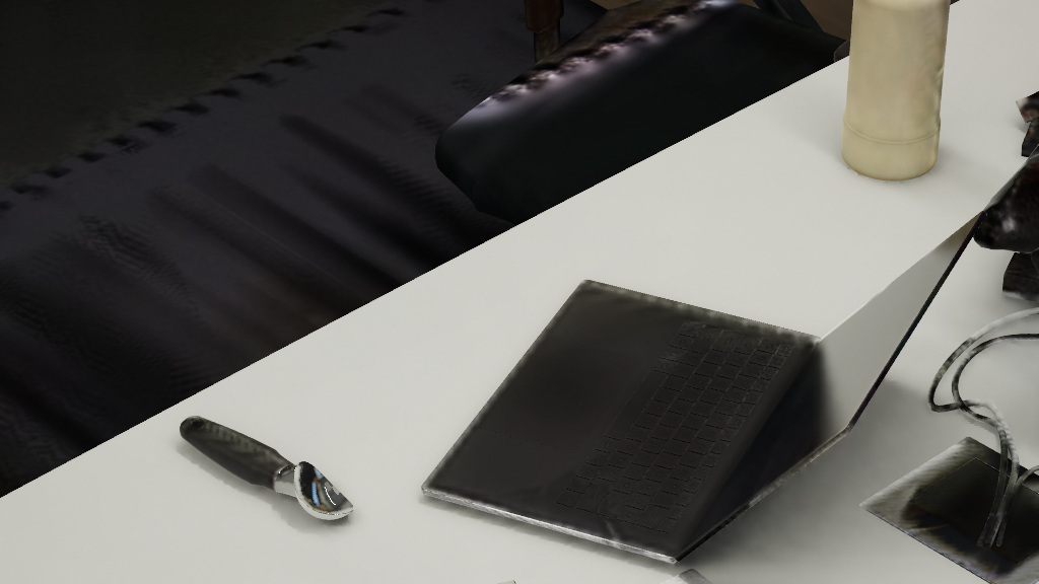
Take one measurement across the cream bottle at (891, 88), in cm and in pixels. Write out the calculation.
Physical size: about 8.9 cm
Endpoints: (847, 85), (941, 92)
Size in pixels = sqrt((941 - 847)^2 + (92 - 85)^2) = 94 px
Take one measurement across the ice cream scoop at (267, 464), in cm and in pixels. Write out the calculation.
Physical size: about 3.4 cm
Endpoints: (257, 485), (275, 449)
Size in pixels = sqrt((275 - 257)^2 + (485 - 449)^2) = 40 px
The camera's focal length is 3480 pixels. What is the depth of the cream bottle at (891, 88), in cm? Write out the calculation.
Depth = focal length * physical size / size in pixels = 3480 * 8.9 / 94 = 329.5 cm
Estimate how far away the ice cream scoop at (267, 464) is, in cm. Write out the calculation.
Depth = focal length * physical size / size in pixels = 3480 * 3.4 / 40 = 295.8 cm
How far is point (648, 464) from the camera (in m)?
2.90
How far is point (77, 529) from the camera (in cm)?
284.2
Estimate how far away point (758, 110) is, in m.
3.41
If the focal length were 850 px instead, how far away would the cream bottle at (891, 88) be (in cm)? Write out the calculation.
Depth = focal length * physical size / size in pixels = 850 * 8.9 / 94 = 80.5 cm
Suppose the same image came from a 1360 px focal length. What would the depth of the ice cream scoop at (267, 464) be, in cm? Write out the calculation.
Depth = focal length * physical size / size in pixels = 1360 * 3.4 / 40 = 115.6 cm
